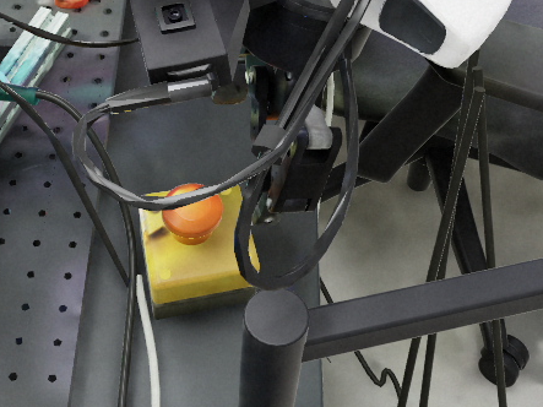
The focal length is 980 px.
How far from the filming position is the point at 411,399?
145.6 cm

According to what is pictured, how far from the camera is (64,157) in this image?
647mm

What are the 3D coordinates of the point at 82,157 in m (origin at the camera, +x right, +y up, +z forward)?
(-0.074, 0.018, 0.382)

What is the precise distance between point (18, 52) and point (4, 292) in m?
0.200

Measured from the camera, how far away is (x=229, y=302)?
26.66 inches

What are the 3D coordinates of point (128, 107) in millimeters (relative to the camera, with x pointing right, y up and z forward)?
(-59, 40, 404)

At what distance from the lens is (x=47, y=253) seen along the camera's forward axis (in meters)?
0.684

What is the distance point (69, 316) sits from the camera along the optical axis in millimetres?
658

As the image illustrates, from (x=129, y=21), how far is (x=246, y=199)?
0.482m

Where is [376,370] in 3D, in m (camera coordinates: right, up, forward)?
(0.157, -0.250, 1.478)

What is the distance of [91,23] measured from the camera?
0.808 metres

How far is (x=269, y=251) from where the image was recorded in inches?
27.88

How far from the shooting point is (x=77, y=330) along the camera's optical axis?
653 mm

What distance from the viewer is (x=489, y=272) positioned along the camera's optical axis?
0.509 metres
